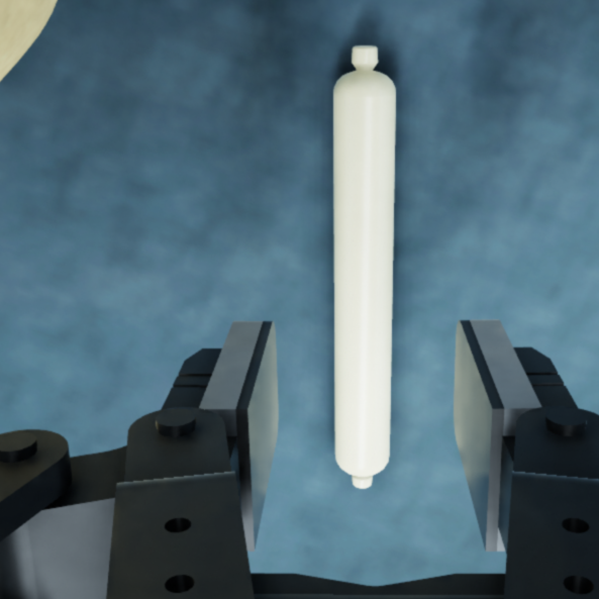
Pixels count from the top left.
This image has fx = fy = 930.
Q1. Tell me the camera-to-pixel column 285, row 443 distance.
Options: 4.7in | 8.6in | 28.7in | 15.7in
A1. 8.6in

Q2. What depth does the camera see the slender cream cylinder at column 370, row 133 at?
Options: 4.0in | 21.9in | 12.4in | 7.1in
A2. 7.1in

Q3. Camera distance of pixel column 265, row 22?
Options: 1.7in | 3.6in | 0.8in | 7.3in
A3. 7.3in

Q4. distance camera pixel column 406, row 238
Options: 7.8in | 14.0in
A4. 7.8in

